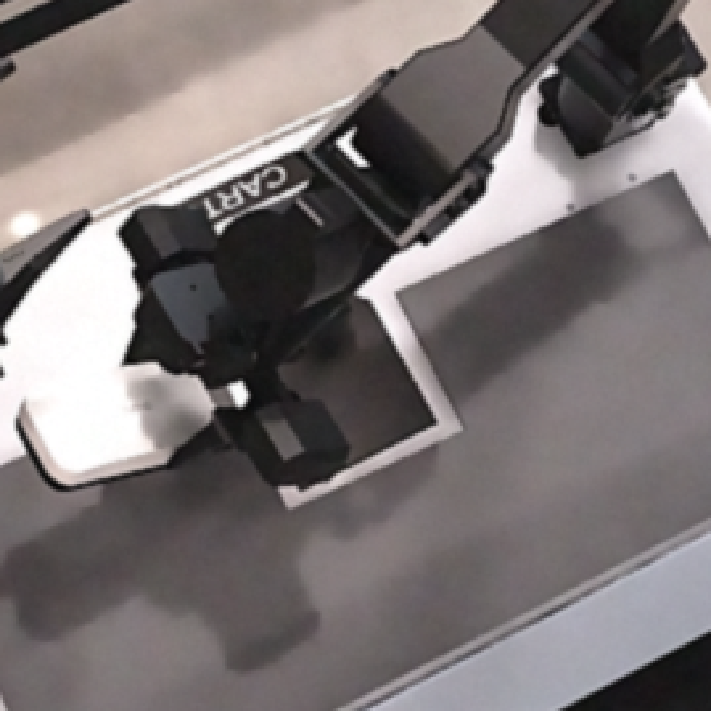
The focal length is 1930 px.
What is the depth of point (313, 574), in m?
1.284
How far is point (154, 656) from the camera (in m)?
1.263
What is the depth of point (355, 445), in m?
1.310
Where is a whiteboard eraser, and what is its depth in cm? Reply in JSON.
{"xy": [96, 421], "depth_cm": 110.4}
